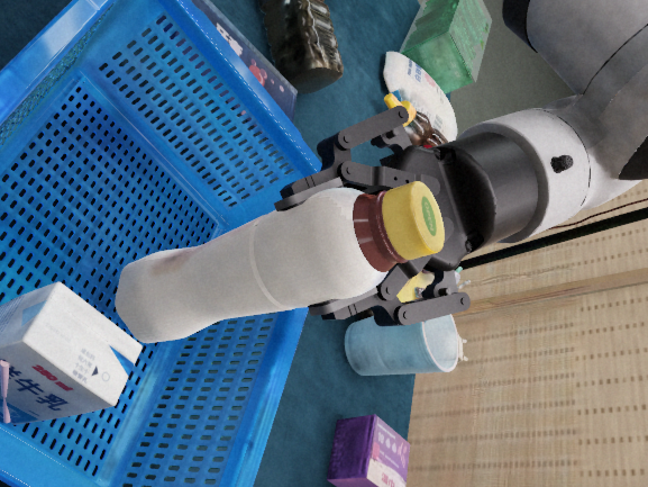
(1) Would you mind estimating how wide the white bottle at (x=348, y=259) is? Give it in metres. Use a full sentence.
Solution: Side to side, the width of the white bottle at (x=348, y=259) is about 0.055 m.
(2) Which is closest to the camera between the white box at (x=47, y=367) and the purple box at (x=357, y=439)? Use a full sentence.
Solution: In this photo, of the white box at (x=47, y=367) and the purple box at (x=357, y=439), the one closer to the camera is the white box.
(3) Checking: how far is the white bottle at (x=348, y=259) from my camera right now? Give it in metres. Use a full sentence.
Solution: The white bottle at (x=348, y=259) lies at roughly 0.338 m from the camera.
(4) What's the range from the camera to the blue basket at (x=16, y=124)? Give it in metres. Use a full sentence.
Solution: The distance between the lens and the blue basket at (x=16, y=124) is 0.438 m.
